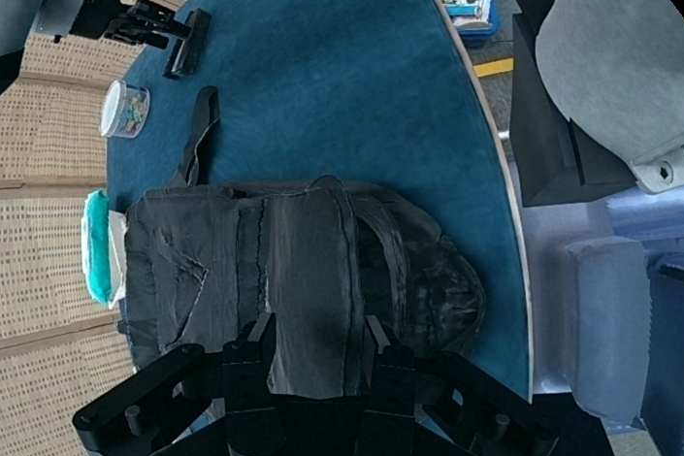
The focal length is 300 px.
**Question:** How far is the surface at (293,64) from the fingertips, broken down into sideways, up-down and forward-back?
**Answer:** Relative to the gripper's fingertips, the surface at (293,64) is positioned 1.0in left, 8.6in up and 6.5in forward.

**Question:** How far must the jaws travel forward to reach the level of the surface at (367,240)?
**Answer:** The fingertips would draw even with the surface at (367,240) after a forward move of 2.6in.

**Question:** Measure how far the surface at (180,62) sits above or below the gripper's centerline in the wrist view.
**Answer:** In the tool frame, the up-or-down offset from the tool line to the surface at (180,62) is 11.2in up.

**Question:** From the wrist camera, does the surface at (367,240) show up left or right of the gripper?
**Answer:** Measured against the claw, the surface at (367,240) lies right.

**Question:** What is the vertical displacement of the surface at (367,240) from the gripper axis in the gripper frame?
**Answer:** In the end effector's frame, the surface at (367,240)'s up/down displacement from the approach line is 1.6in up.

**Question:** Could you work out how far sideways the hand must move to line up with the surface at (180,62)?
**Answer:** The lateral shift required before the jaws line up with the surface at (180,62) is 7.8in left.

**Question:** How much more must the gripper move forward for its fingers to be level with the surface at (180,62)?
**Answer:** Depth-wise, along the approach, the surface at (180,62) lies in front of the fingers by 9.9in.

